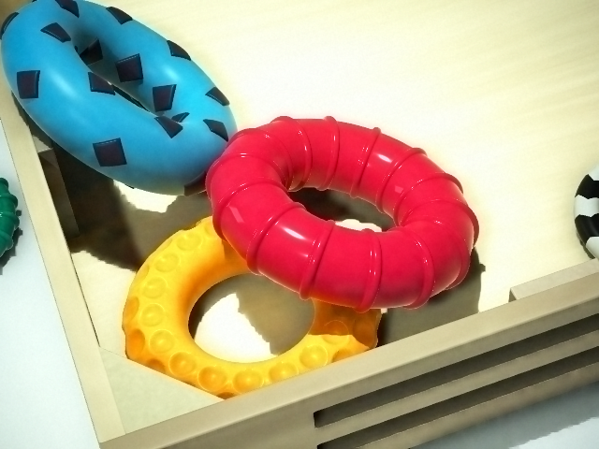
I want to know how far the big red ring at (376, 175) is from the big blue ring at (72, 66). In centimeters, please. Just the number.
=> 11.3
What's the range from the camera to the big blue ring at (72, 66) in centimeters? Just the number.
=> 44.9
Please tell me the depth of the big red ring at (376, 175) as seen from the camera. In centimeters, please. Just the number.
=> 47.6
